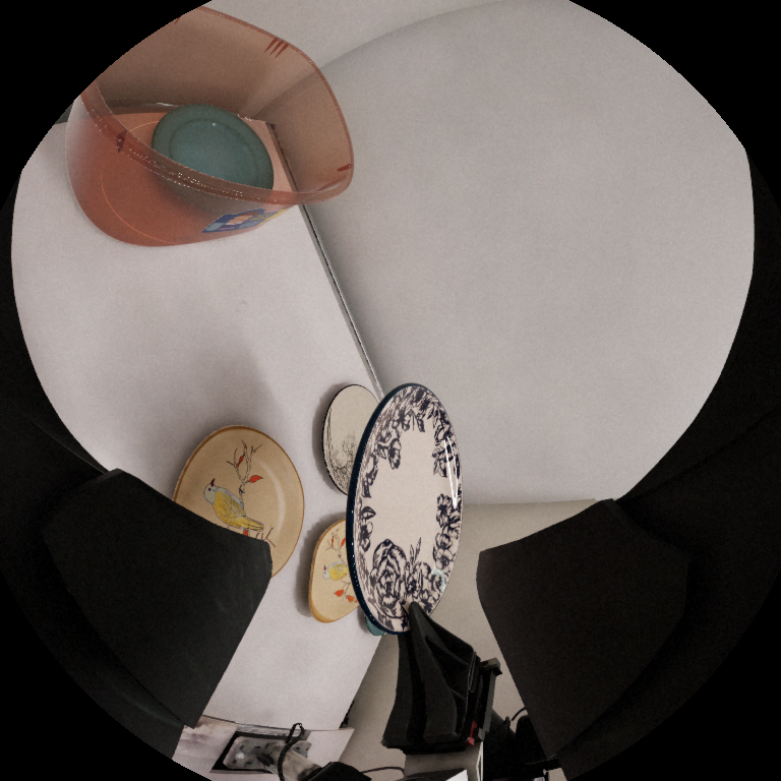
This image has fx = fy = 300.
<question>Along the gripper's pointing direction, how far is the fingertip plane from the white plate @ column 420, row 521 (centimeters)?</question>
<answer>about 16.6 cm</answer>
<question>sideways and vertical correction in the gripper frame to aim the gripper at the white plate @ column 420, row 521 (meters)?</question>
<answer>right 0.033 m, then down 0.094 m</answer>
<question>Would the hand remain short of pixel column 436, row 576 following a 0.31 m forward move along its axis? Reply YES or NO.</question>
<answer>NO</answer>
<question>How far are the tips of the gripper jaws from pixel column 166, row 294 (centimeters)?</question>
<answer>about 35.2 cm</answer>
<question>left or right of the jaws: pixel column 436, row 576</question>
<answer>right</answer>
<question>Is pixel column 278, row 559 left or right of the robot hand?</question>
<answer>left</answer>
